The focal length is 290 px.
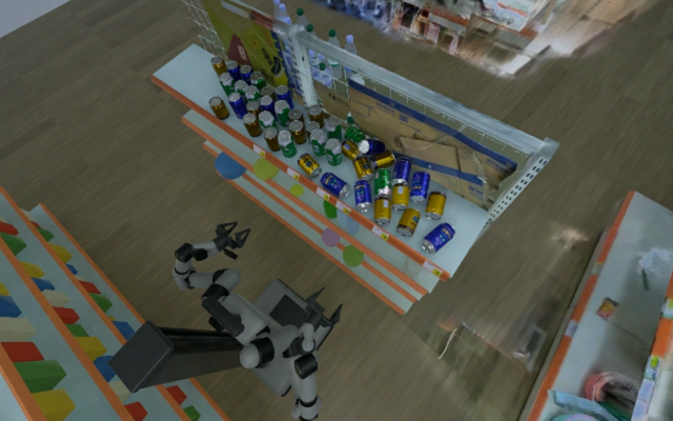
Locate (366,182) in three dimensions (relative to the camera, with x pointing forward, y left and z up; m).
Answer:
(1.101, -0.115, 0.107)

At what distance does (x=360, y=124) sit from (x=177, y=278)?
40.96 inches

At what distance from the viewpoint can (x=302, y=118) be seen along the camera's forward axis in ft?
4.065

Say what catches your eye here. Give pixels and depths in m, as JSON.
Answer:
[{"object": "standing gold can", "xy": [216, 103], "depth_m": 1.299}, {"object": "blue can", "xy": [333, 187], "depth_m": 1.106}]

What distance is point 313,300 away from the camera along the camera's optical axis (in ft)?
3.344

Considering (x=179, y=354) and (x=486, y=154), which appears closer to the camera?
(x=179, y=354)

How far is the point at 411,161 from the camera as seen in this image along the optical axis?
115.0 cm

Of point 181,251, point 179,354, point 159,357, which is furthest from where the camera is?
point 181,251

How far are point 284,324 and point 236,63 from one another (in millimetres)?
1419

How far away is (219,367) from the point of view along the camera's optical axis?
107.7 cm

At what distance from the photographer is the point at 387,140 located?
45.09 inches

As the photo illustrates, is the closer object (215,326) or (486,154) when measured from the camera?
(486,154)

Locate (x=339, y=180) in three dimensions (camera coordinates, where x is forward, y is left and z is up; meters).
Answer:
(1.111, -0.010, 0.116)

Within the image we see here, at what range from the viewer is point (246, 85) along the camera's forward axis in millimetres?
1303

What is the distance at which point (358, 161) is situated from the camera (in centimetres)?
114.2

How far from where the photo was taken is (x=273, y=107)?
49.68 inches

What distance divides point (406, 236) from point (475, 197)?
0.292 meters

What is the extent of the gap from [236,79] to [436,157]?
102.7cm
